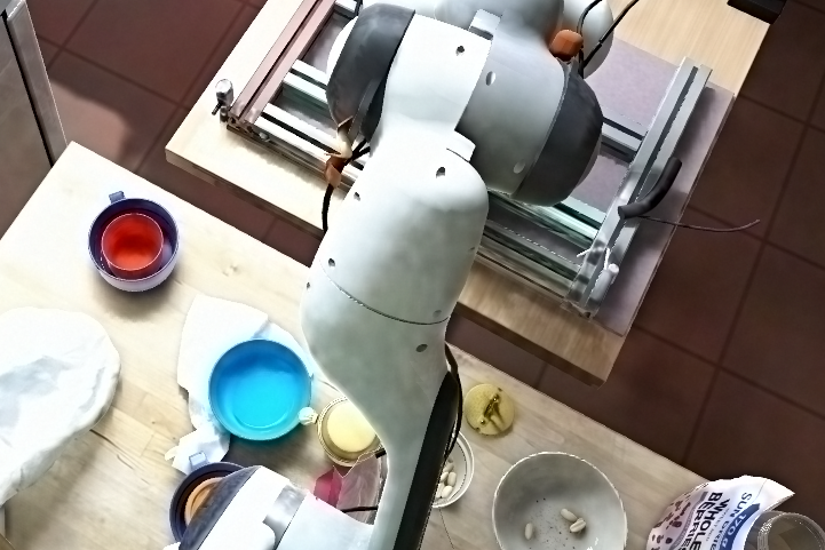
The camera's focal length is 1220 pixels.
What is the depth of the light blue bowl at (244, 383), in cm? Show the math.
True size ≈ 11.6 cm
Edge pixels: (223, 353), (296, 426)
Apparent size = √((296 - 223)² + (426 - 353)²) = 103 px
Depth = focal length · true size / apparent size = 1220 · 11.6 / 103 = 137.4 cm
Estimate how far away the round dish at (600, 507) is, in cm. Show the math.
True size ≈ 14.2 cm
Edge pixels: (492, 521), (626, 521)
Apparent size = 626 - 492 = 134 px
Depth = focal length · true size / apparent size = 1220 · 14.2 / 134 = 129.3 cm
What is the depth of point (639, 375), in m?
2.34
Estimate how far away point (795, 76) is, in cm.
265.5
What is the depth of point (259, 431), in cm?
137.2
